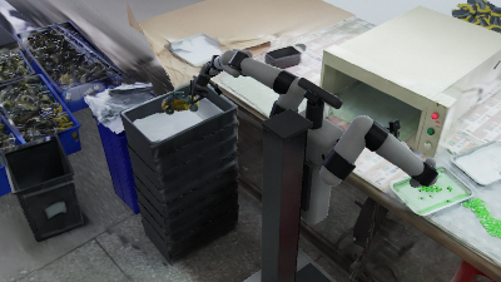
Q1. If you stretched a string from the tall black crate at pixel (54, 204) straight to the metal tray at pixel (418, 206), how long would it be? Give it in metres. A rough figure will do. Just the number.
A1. 1.8

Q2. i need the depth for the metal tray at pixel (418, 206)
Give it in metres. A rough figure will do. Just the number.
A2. 2.0

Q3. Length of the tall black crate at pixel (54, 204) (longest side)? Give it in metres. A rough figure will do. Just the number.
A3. 0.5

